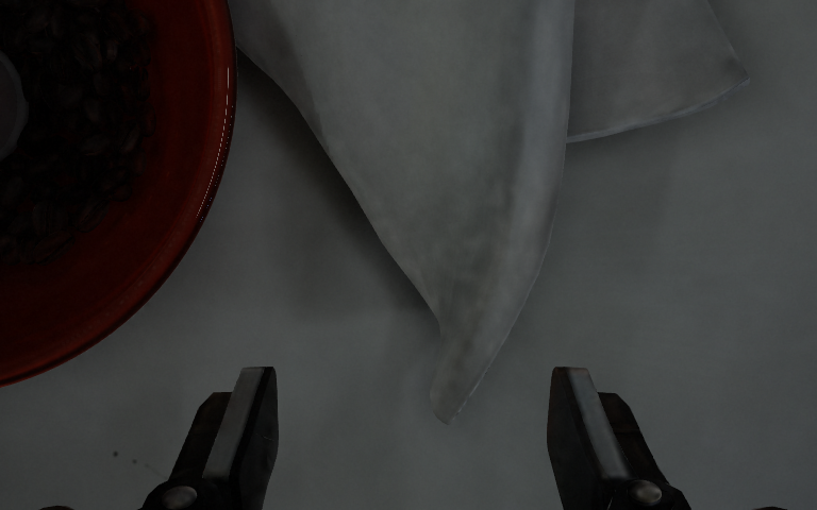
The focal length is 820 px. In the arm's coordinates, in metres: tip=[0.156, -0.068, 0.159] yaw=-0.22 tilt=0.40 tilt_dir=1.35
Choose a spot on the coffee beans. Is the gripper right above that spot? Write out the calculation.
Coffee beans: at (46, 238)
Going straight down, the gripper lands at: (411, 338)
Error right in the picture ≈ -0.112 m
Error up in the picture ≈ 0.031 m
Picture right, in the arm's axes = (cos(yaw), sin(yaw)) = (cos(-0.22), sin(-0.22)) = (0.976, -0.218)
Picture up, in the arm's axes = (-sin(yaw), cos(yaw)) = (0.218, 0.976)
Move = error right × picture right + error up × picture up = -0.112 × (0.976, -0.218) + 0.031 × (0.218, 0.976) = (-0.103, 0.055) m
Target = tip + move = (0.156, -0.068) + (-0.103, 0.055) = (0.053, -0.013) m
Distance to move = √((-0.103)² + 0.055²) = 0.117 m
Lined up (within 0.02 m)? 0.117 ≥ 0.02, so no
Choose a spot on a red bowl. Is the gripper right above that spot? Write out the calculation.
Red bowl: at (148, 234)
Going straight down, the gripper lands at: (411, 338)
Error right in the picture ≈ -0.077 m
Error up in the picture ≈ 0.033 m
Picture right, in the arm's axes = (cos(yaw), sin(yaw)) = (cos(-0.22), sin(-0.22)) = (0.976, -0.218)
Picture up, in the arm's axes = (-sin(yaw), cos(yaw)) = (0.218, 0.976)
Move = error right × picture right + error up × picture up = -0.077 × (0.976, -0.218) + 0.033 × (0.218, 0.976) = (-0.068, 0.049) m
Target = tip + move = (0.156, -0.068) + (-0.068, 0.049) = (0.088, -0.019) m
Distance to move = √((-0.068)² + 0.049²) = 0.084 m
Lined up (within 0.02 m)? 0.084 ≥ 0.02, so no
